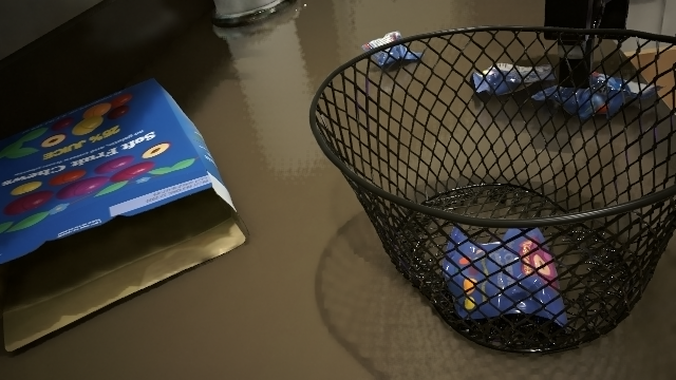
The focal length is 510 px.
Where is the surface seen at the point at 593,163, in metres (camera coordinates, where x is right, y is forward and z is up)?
(0.180, 0.363, 0.019)

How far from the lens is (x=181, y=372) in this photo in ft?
0.947

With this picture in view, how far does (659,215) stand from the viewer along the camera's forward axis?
0.181 m

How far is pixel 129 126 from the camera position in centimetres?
46.5

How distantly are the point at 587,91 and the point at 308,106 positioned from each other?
0.881ft

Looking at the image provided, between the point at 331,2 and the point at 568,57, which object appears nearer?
the point at 568,57

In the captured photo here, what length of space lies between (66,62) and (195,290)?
43.7 centimetres

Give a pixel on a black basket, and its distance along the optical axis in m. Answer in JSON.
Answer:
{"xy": [375, 215], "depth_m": 0.253}

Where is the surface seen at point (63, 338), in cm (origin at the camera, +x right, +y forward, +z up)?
(-17.7, 33.2, -9.6)

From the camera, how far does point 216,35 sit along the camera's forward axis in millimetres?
858

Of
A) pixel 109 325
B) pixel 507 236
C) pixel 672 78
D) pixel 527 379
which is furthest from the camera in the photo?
pixel 672 78

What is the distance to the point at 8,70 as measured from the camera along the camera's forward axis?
21.59 inches

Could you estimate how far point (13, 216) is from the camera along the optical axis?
355 mm

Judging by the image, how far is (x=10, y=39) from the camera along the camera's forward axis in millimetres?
573

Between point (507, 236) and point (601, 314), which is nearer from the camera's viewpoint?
point (601, 314)

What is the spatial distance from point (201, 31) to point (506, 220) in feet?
2.745

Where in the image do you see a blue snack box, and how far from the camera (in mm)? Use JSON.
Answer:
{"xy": [105, 227], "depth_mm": 430}

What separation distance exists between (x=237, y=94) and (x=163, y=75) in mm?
187

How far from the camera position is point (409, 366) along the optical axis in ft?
0.853

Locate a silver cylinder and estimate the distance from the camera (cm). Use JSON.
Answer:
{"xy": [245, 20], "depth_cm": 85.4}
